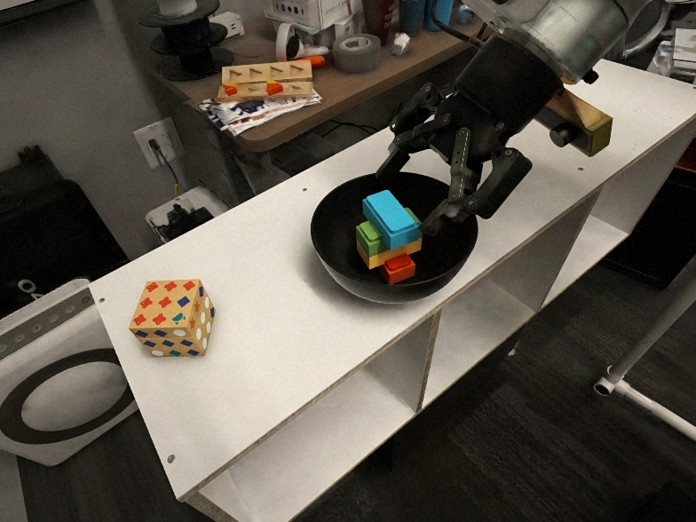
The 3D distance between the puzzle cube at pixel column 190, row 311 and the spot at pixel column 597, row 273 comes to 59.8 in.
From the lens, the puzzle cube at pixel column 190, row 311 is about 15.2 in away.
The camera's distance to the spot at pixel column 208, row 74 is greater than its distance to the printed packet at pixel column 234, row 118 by 6.4 in.
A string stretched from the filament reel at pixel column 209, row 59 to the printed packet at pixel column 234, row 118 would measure 12.7 in.
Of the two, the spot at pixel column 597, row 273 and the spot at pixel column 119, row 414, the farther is the spot at pixel column 597, row 273.
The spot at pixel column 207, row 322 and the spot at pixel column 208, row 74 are 33.5 in apart.
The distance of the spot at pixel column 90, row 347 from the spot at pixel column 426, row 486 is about 36.0 in.
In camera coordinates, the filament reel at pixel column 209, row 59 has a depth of 41.9 in.
